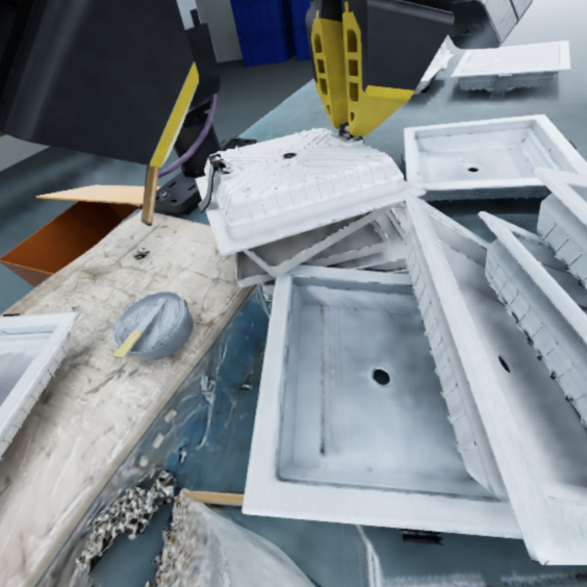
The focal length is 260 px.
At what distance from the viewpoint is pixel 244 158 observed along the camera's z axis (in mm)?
220

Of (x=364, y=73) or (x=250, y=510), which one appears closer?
(x=250, y=510)

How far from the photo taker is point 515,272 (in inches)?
4.97

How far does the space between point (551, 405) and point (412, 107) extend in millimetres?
520

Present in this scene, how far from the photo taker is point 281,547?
0.391ft

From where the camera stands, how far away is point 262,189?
6.52 inches

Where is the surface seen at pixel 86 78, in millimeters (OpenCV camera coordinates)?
(-50, -51, 67)

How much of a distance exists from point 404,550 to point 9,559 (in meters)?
0.214

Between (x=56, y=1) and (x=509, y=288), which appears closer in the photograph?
(x=56, y=1)

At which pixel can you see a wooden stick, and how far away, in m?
(150, 180), 0.127 m

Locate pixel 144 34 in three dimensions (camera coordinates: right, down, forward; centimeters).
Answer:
(-4.0, -6.7, 7.5)

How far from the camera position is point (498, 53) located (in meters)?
0.489

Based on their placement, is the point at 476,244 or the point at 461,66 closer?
the point at 476,244

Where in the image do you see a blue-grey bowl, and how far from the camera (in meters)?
(158,345), 0.183 meters

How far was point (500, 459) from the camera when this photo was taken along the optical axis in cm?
6.1

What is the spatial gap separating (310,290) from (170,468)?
15.0 cm

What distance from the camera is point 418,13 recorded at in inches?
6.13

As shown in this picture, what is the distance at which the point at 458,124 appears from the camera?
1.096 ft

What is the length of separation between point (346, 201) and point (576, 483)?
181mm
